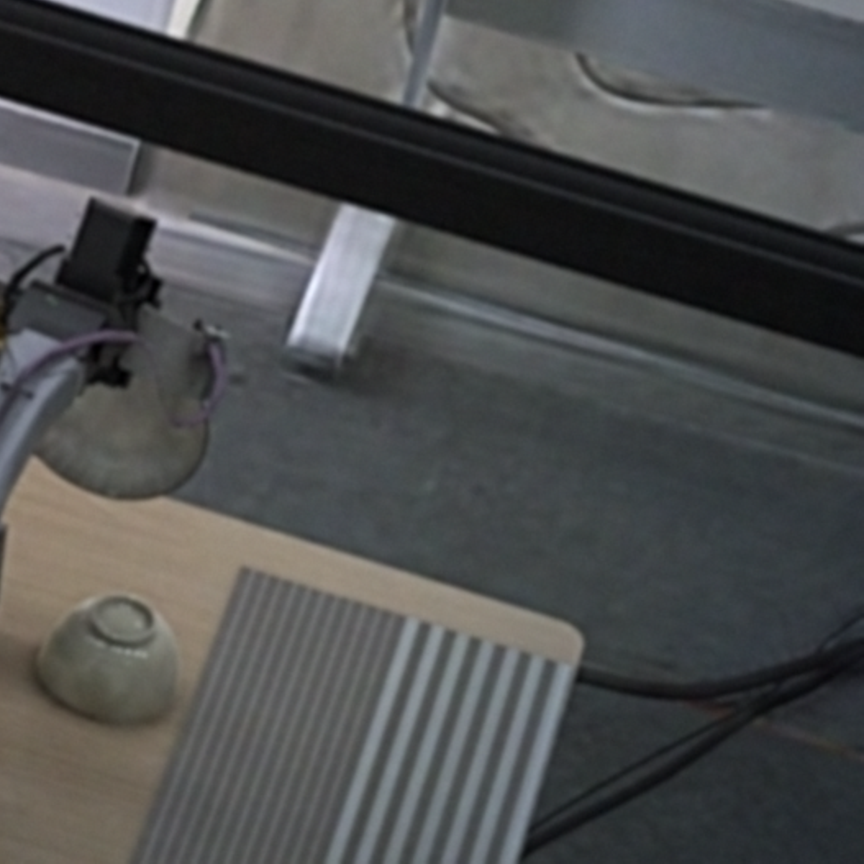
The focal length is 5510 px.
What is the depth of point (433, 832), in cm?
455.7
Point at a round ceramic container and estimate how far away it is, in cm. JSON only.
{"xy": [125, 646], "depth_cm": 458.6}
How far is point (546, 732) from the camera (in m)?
4.68
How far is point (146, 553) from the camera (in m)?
4.78
